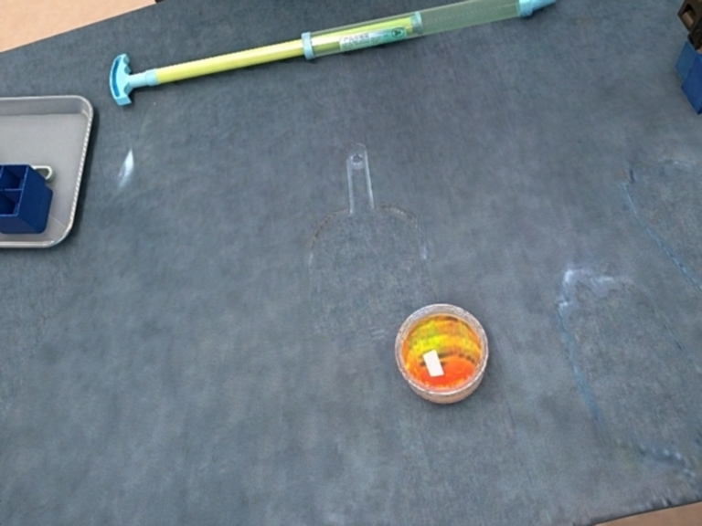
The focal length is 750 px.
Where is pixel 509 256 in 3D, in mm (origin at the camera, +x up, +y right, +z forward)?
(7, 167, 789)

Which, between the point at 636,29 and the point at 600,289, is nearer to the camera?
the point at 600,289

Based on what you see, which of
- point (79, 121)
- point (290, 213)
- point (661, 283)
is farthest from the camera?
point (79, 121)

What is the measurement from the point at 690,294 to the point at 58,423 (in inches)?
26.36

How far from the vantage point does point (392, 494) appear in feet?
2.383

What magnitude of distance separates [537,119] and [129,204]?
1.573 ft

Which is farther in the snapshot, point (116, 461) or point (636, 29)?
point (636, 29)

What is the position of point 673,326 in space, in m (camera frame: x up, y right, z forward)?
(-0.063, 0.318, 0.739)

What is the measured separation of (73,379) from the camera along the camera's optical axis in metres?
0.817

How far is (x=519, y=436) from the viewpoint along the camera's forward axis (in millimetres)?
727

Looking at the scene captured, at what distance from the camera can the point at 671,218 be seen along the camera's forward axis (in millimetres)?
776

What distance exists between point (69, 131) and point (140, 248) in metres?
0.194

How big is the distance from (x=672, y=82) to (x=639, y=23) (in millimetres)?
85

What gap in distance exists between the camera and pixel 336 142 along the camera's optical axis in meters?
0.866

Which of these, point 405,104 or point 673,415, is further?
point 405,104

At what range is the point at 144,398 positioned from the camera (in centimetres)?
79.7

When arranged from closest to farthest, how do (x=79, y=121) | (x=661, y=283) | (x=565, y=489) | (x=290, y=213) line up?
(x=565, y=489)
(x=661, y=283)
(x=290, y=213)
(x=79, y=121)

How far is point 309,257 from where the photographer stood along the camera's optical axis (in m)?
0.823

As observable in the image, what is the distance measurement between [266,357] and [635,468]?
1.244 feet

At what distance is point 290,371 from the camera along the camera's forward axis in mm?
783

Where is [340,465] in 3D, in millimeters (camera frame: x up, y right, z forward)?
(-201, -10, 743)

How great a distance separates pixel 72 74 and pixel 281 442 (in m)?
0.547

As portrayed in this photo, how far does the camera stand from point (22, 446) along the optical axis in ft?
2.625
